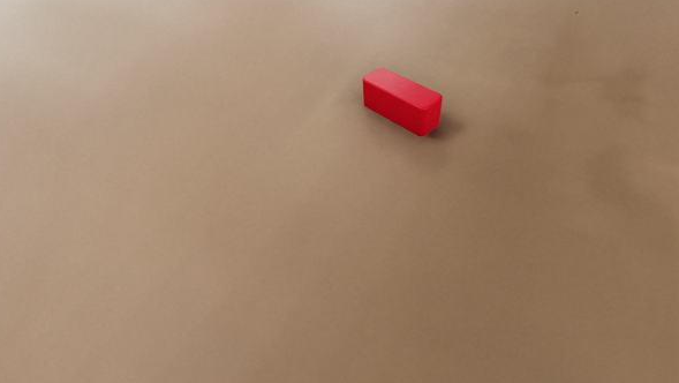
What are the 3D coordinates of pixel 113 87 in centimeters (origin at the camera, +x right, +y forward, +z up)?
(-11.2, 18.9, 5.2)

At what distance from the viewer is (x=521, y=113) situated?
145 millimetres

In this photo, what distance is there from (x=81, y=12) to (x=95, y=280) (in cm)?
23.6

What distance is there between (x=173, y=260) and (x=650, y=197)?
0.475ft

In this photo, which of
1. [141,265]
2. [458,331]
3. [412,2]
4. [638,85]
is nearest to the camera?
[458,331]

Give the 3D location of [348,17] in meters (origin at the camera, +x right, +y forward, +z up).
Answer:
(0.005, 0.215, 0.098)

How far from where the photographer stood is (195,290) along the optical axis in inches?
4.22

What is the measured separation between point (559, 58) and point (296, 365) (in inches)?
6.51

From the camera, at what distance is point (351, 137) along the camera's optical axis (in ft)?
0.48

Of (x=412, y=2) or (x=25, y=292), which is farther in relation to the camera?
(x=412, y=2)

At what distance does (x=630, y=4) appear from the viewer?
0.635ft

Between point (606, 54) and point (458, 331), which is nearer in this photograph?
point (458, 331)

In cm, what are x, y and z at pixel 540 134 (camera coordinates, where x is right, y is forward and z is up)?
(7.2, 13.6, 2.0)

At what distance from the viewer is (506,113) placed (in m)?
0.15

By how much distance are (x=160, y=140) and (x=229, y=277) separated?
7.8 cm

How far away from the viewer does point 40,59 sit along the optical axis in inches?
8.58

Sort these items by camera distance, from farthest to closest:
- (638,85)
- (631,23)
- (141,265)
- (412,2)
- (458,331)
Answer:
(412,2)
(631,23)
(638,85)
(141,265)
(458,331)

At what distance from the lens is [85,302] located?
0.11 metres

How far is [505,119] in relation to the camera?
143 mm

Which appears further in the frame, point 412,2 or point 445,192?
point 412,2

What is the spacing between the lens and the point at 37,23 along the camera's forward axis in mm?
255

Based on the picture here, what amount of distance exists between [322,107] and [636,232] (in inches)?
4.53

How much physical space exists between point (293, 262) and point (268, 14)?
176 millimetres
